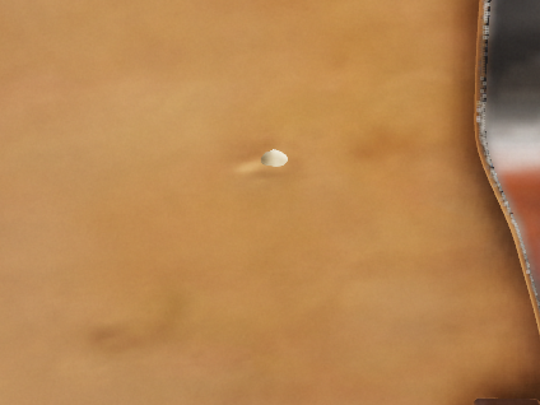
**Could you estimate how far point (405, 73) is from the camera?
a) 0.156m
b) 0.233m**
a)

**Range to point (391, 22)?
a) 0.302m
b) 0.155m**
b)

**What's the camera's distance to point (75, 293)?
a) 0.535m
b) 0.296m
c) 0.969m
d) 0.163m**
d)

